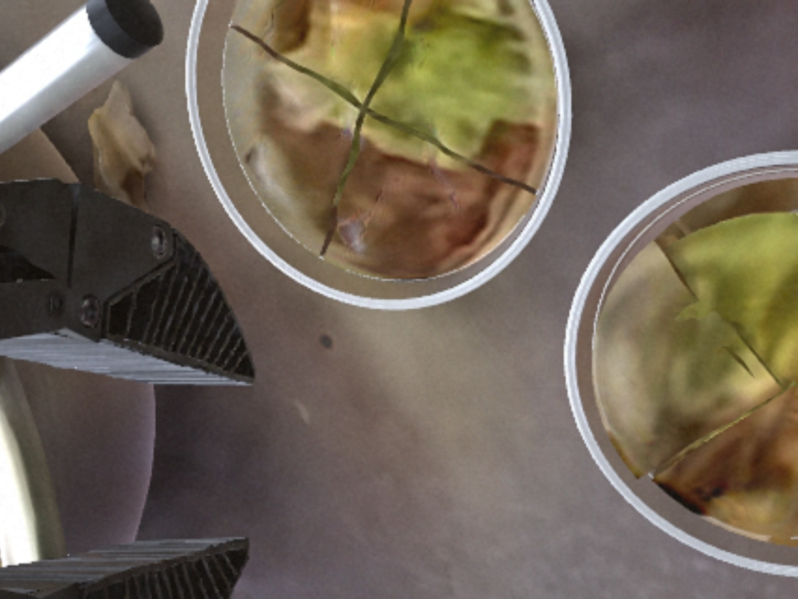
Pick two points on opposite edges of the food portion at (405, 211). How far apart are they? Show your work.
True span ≈ 5.8 cm
Edges: (344, 184), (490, 249)
Apparent span = √((490 - 344)² + (249 - 184)²) = 160 px
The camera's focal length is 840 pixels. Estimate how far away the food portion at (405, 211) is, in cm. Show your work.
Distance from the camera = focal length · true span / apparent span = 840 · 5.8 / 160 = 30.4 cm
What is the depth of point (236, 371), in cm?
19.6
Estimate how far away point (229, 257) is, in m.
0.44
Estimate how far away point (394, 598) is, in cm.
47.1
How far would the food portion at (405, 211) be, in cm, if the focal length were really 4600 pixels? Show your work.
Distance from the camera = focal length · true span / apparent span = 4600 · 5.8 / 160 = 166.8 cm
